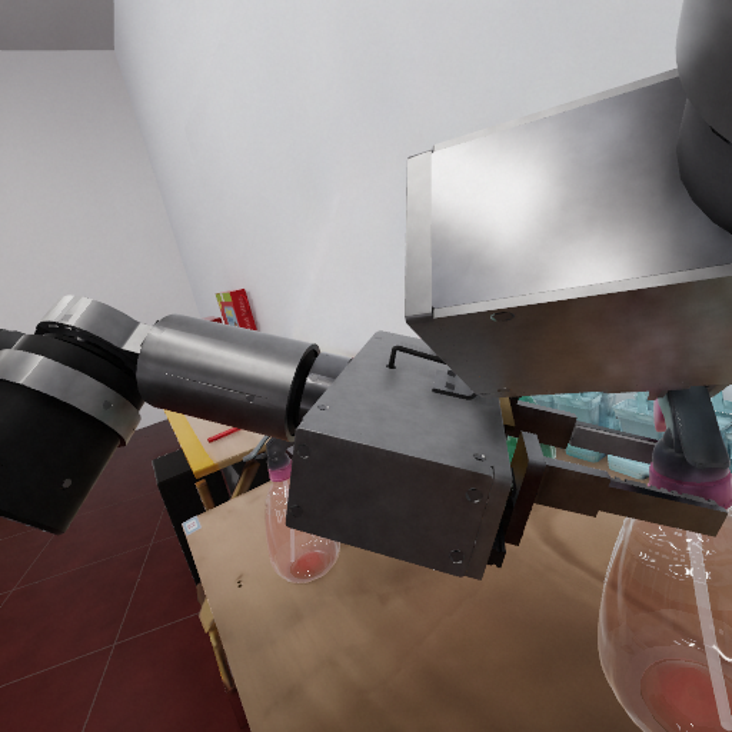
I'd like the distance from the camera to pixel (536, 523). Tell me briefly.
The picture puts pixel (536, 523) at a depth of 0.53 meters.
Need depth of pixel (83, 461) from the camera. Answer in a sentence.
Seen from the camera, pixel (83, 461) lies at a depth of 0.21 meters.
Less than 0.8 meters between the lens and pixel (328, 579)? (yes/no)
Yes.
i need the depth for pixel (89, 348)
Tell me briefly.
The distance between the lens and pixel (89, 348) is 0.22 meters.
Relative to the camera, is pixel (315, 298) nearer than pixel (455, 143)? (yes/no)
No.
